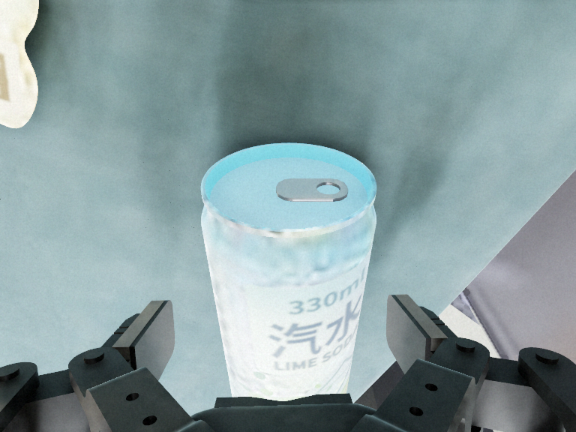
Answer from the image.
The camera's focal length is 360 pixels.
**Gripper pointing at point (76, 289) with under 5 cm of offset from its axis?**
No.

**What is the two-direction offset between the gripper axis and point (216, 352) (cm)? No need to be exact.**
4 cm to the left and 5 cm down.

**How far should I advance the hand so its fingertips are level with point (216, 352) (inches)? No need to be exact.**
2 in.

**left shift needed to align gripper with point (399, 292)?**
No.

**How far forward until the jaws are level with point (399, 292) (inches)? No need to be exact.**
1 in.

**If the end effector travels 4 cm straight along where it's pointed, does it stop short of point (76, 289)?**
No.

